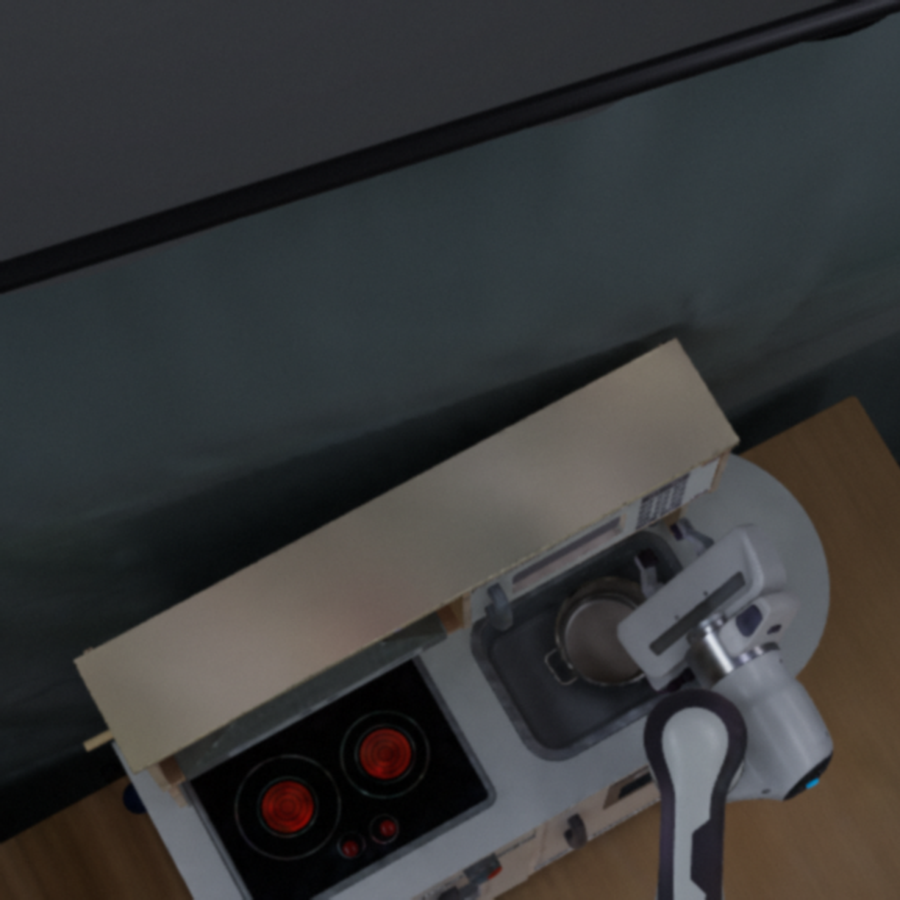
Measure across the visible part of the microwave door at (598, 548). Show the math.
Actual span: about 27.0 cm
Opposite edges: (470, 619), (710, 488)
Span in pixels = sqrt((710 - 470)^2 + (619 - 488)^2) = 273 px
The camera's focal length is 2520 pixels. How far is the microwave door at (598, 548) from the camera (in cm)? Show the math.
Depth = focal length * actual span / span in pixels = 2520 * 27.0 / 273 = 249.2 cm
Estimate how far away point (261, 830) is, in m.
2.627
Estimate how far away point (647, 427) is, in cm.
235.6
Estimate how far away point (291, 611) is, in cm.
228.7
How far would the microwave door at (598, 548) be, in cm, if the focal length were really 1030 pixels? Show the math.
Depth = focal length * actual span / span in pixels = 1030 * 27.0 / 273 = 101.9 cm
